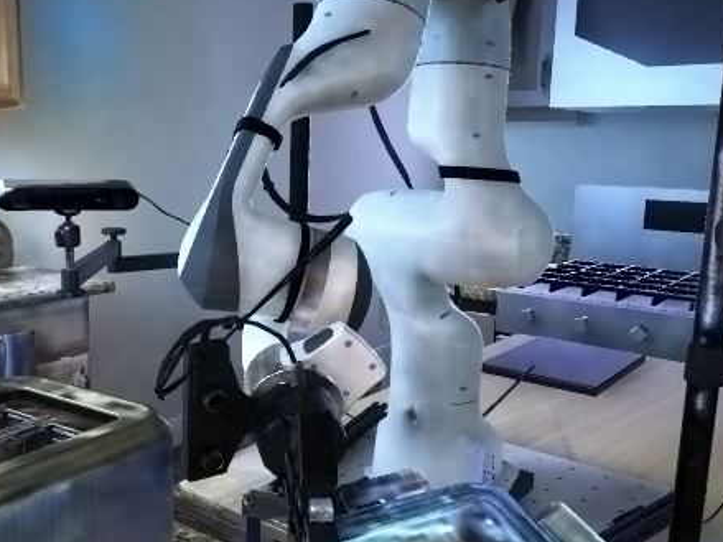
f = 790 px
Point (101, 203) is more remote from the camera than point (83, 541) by 48.7 centimetres.
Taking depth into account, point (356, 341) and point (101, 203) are 44.4 centimetres apart.
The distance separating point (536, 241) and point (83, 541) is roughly 58.0 centimetres.
